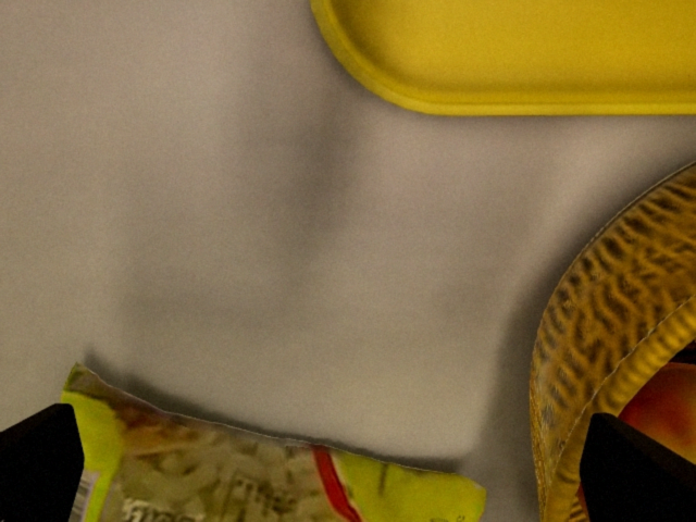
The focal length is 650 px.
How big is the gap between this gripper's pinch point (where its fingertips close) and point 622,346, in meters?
0.098

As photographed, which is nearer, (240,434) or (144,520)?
(144,520)

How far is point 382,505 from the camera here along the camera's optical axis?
25.8cm

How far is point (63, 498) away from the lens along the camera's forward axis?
10.8 centimetres

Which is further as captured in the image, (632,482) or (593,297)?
(593,297)

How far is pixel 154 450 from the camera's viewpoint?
0.796ft

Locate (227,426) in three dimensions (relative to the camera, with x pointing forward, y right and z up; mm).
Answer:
(270, -50, -69)

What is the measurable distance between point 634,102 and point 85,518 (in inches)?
9.24

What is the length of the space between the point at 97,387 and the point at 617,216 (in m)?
0.202

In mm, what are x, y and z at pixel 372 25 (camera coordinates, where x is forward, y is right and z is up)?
(201, 8, 73)

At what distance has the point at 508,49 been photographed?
8.06 inches

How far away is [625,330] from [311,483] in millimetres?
142

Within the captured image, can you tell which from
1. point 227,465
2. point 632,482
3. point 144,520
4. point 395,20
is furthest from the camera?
point 227,465

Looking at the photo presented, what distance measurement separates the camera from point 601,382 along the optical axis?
17.5cm

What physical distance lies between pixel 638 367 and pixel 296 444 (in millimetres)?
155

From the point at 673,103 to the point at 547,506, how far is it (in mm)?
126

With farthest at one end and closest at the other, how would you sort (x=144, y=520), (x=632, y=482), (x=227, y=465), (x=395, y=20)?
(x=227, y=465) → (x=144, y=520) → (x=395, y=20) → (x=632, y=482)

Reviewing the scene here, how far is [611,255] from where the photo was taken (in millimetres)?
213

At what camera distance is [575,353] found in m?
0.199

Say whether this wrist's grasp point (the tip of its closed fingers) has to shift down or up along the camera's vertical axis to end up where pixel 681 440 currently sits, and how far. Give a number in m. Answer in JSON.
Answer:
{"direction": "down", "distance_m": 0.026}

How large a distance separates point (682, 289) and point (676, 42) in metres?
0.088

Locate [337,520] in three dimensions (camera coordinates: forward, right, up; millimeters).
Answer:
(249, -4, -100)

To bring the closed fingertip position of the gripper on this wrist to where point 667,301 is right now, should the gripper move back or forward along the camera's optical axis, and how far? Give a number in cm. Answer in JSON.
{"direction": "forward", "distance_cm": 5.3}

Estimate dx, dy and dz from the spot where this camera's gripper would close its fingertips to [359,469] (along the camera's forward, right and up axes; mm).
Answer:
(156, 7, -56)

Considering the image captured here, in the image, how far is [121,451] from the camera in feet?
0.779

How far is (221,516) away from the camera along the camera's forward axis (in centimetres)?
24.0

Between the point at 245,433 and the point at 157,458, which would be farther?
the point at 245,433
